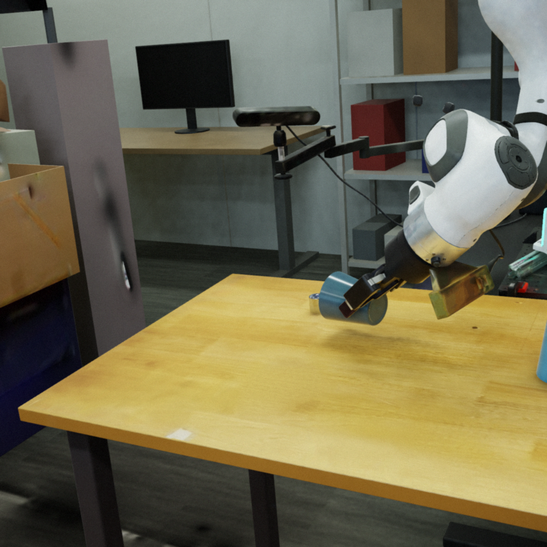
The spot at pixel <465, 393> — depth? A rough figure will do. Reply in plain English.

98 centimeters.

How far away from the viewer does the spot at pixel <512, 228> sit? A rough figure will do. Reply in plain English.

Looks like 183 centimeters.

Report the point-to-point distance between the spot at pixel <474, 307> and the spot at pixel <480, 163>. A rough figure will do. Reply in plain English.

About 40 centimeters, straight-line.

